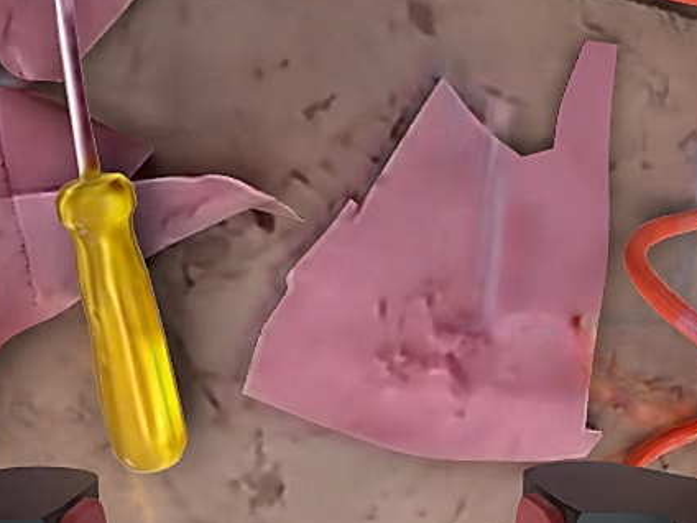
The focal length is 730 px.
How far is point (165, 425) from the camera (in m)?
0.22
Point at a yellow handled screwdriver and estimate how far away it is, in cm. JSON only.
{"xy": [142, 342], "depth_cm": 20.9}
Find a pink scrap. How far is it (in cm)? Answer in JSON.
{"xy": [408, 361], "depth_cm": 23.9}
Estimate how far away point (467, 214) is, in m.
0.23
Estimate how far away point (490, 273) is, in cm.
23.7
